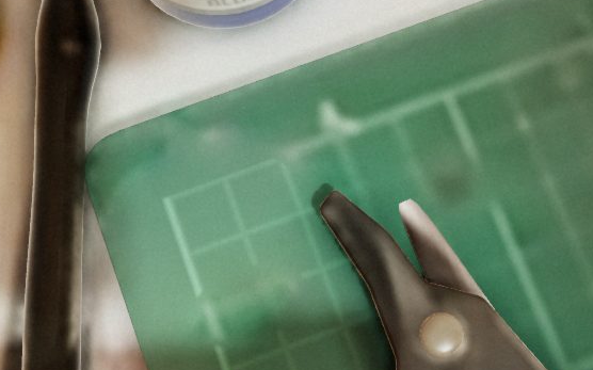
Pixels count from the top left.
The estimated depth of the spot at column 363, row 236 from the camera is 12.9 centimetres.
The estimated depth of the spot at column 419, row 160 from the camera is 13.8 centimetres.
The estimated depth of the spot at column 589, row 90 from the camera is 13.9 centimetres.
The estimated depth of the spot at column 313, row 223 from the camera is 13.6 centimetres.
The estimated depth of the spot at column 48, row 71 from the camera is 14.0 centimetres.
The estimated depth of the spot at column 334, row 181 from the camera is 13.8 centimetres.
